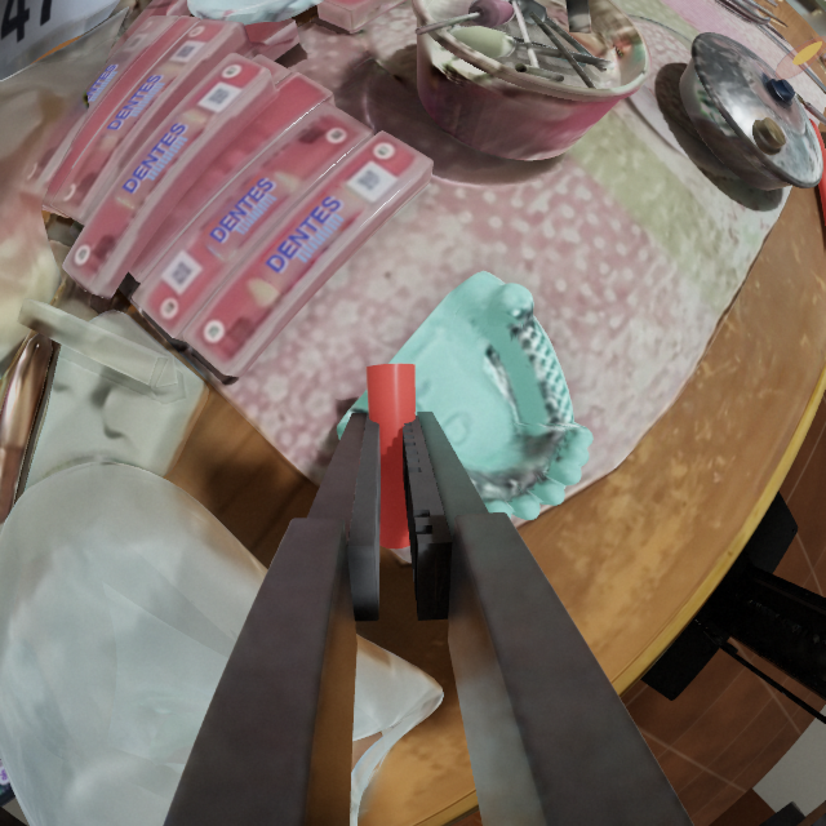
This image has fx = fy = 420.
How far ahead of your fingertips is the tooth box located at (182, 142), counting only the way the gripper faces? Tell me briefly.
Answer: About 26 mm.
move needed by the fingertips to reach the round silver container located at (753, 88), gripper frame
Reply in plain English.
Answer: 154 mm right, 141 mm up and 29 mm forward from the fingertips.
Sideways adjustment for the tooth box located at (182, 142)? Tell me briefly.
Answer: 64 mm left.
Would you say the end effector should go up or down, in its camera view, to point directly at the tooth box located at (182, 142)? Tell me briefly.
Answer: Up, in the camera frame.
